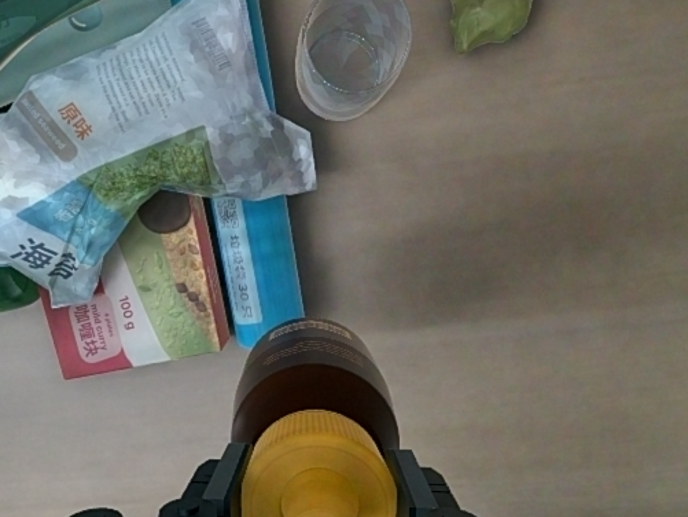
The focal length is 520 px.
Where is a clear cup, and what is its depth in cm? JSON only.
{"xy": [341, 68], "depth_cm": 29.1}
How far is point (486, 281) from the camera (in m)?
0.322
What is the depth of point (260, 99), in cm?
26.5
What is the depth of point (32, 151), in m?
0.245
